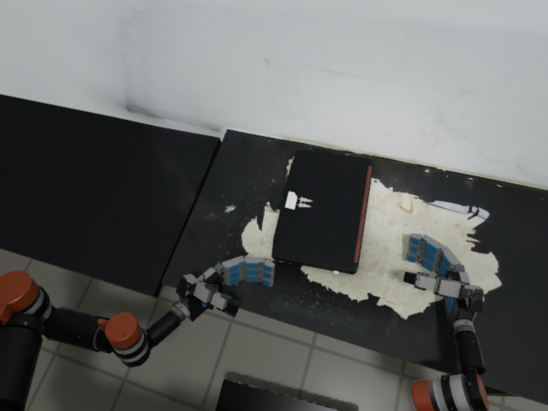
1. Who's farther from the camera here, pixel (39, 334) or pixel (335, 183)? Answer in a sentence.
As for pixel (39, 334) and pixel (335, 183), the farther away is pixel (335, 183).
2. Tell me the distance between the camera and the black closed laptop at (314, 181). In cm, please. Answer in a sentence.
The black closed laptop at (314, 181) is at a depth of 131.1 cm.
3. distance camera pixel (283, 209)
In cm, please. Answer in a sentence.
The camera sees pixel (283, 209) at a depth of 128.4 cm.
4. If you measured straight from the black closed laptop at (314, 181) to pixel (8, 350) with a ruler, what would you get (cm)? Answer in a sentence.
Measured point to point, the black closed laptop at (314, 181) and pixel (8, 350) are 91.7 cm apart.
5. Work out how far pixel (335, 183) is from pixel (55, 334). In cm, please. Answer in a sentence.
Between pixel (335, 183) and pixel (55, 334), the distance is 87.6 cm.
6. quick check: pixel (55, 334) or pixel (336, 252) closer to cam? Answer in a sentence.
In the comparison between pixel (55, 334) and pixel (336, 252), the closer to the camera is pixel (55, 334).
7. Would you say pixel (8, 350) sits under 100 cm away from the camera?
Yes
